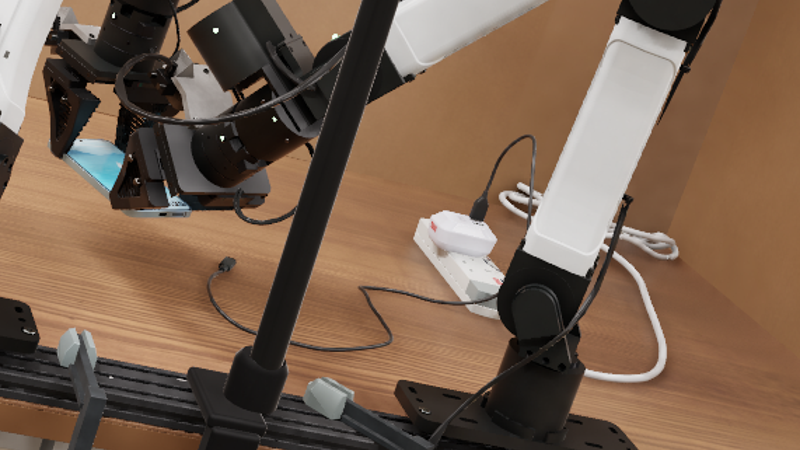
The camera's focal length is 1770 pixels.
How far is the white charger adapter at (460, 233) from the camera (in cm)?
184.7
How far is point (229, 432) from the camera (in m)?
1.274
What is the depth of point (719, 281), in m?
2.147
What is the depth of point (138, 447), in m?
1.302
